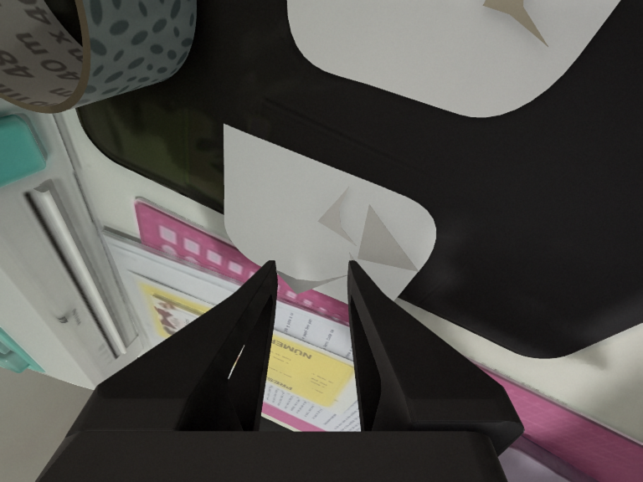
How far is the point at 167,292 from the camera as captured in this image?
0.775 feet

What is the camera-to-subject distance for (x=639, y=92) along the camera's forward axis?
0.262ft

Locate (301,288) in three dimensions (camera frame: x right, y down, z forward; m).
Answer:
(-0.009, 0.022, 0.129)

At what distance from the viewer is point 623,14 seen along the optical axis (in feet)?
0.235

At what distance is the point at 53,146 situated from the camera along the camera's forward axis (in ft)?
0.526

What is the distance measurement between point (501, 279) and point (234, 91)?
0.144 meters

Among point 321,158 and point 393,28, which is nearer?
point 393,28

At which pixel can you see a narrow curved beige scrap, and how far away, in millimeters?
[513,7], 74 millimeters

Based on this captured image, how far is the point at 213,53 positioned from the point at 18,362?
0.392m

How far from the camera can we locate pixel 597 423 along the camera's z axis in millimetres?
182

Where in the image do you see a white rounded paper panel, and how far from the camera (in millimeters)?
[279, 215], 148 millimeters

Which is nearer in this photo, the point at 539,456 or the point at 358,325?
the point at 358,325

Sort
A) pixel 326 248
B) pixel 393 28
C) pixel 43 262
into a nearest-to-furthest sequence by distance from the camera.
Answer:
pixel 393 28, pixel 326 248, pixel 43 262

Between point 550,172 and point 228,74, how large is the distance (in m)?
0.124

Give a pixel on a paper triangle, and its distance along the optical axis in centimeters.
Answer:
(375, 242), 13.8 centimeters

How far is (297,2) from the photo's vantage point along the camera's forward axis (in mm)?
89

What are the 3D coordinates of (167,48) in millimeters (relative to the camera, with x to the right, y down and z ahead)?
(-53, -66, 97)

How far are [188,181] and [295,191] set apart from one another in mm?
62

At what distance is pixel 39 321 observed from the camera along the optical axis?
229 millimetres

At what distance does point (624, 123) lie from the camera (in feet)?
0.279
